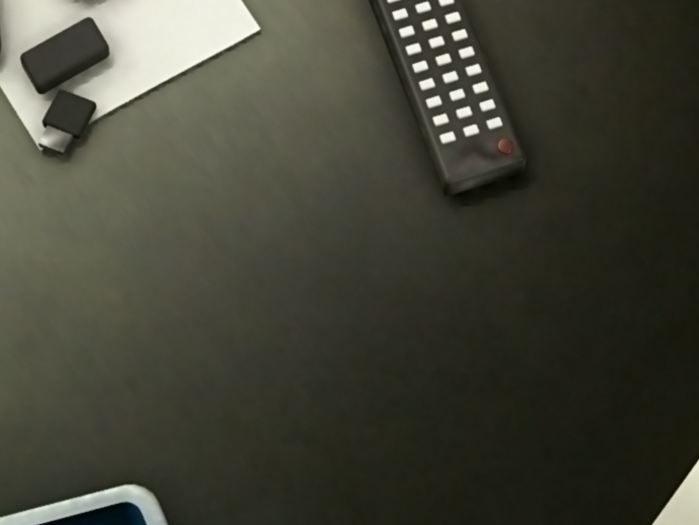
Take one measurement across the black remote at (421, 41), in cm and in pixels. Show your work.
Physical size ≈ 4.6 cm
Edges: (390, 54), (472, 22)
Apparent size = √((472 − 390)² + (54 − 22)²) = 88 px
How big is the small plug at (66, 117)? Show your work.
Physical size ≈ 3.4 cm
Edges: (50, 150), (78, 96)
Apparent size = √((78 − 50)² + (150 − 96)²) = 61 px
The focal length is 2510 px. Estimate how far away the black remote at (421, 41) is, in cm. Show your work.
Depth = focal length × physical size ÷ apparent size = 2510 × 4.6 ÷ 88 = 131.2 cm
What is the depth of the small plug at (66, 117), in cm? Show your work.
Depth = focal length × physical size ÷ apparent size = 2510 × 3.4 ÷ 61 = 139.9 cm
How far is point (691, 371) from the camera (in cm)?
126.3
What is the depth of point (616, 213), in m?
1.296
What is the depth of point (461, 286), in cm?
128.4
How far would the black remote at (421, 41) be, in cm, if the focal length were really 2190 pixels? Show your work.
Depth = focal length × physical size ÷ apparent size = 2190 × 4.6 ÷ 88 = 114.5 cm
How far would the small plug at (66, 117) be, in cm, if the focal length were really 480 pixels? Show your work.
Depth = focal length × physical size ÷ apparent size = 480 × 3.4 ÷ 61 = 26.8 cm
